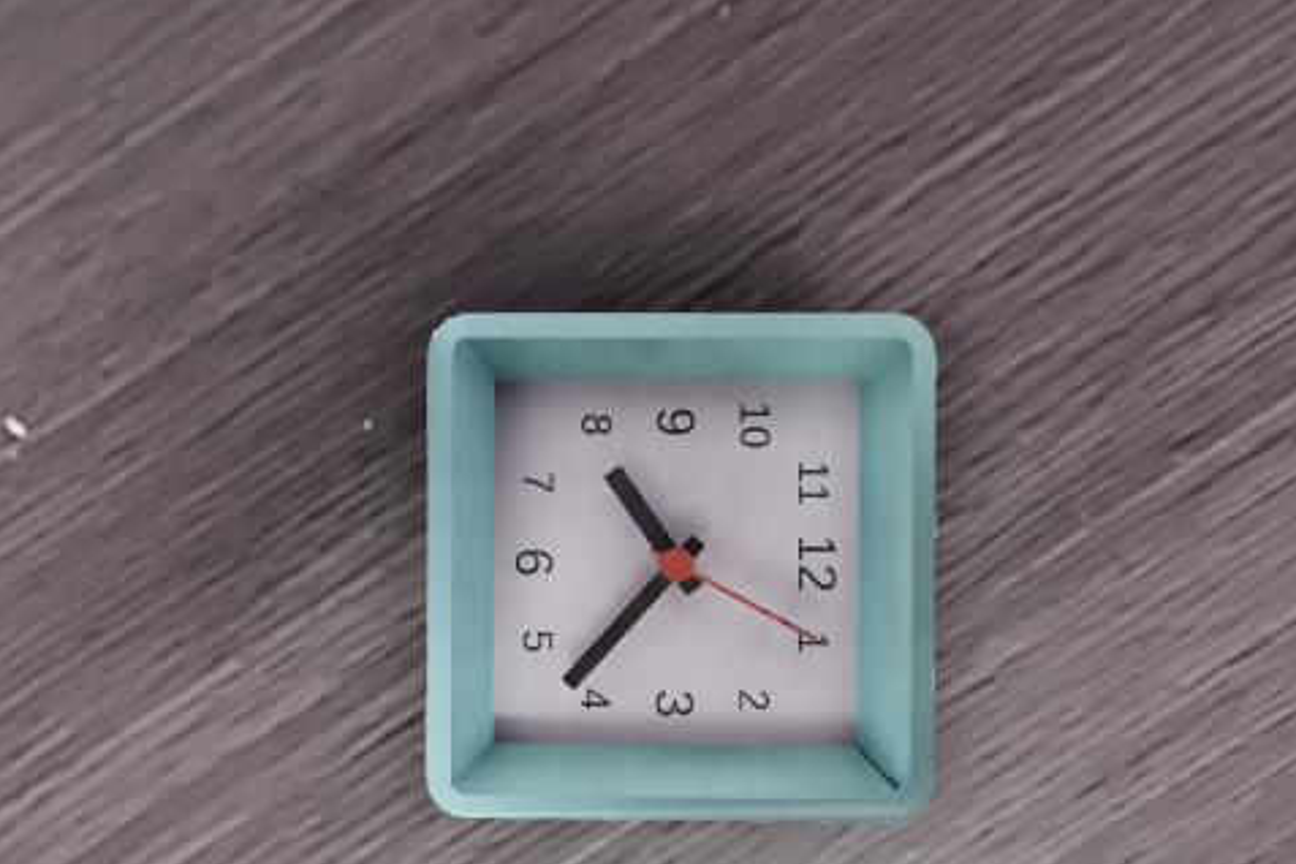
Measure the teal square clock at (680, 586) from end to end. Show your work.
Physical span ≈ 6.0 cm
Edges: (680, 313), (680, 820)
Apparent span = 820 - 313 = 507 px
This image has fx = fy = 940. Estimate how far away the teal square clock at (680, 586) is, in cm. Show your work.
Distance = focal length * physical span / apparent span = 940 * 6.0 / 507 = 11.1 cm
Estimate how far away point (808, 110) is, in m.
0.14
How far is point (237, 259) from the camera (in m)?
0.14
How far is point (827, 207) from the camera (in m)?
0.14
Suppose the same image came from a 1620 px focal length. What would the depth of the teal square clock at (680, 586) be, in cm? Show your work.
Distance = focal length * physical span / apparent span = 1620 * 6.0 / 507 = 19.2 cm
